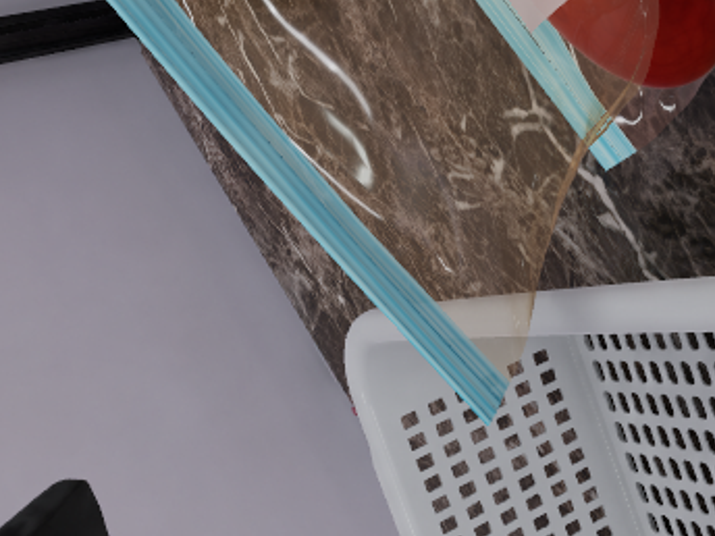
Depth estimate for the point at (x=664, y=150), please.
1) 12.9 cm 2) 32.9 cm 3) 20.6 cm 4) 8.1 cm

2

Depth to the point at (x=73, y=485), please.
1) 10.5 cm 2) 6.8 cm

1

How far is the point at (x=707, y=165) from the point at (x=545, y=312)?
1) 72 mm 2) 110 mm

2

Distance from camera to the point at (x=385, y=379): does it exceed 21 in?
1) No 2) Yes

1

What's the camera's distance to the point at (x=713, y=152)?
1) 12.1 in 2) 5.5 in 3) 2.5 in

1

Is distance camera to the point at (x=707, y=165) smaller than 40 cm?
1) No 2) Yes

2

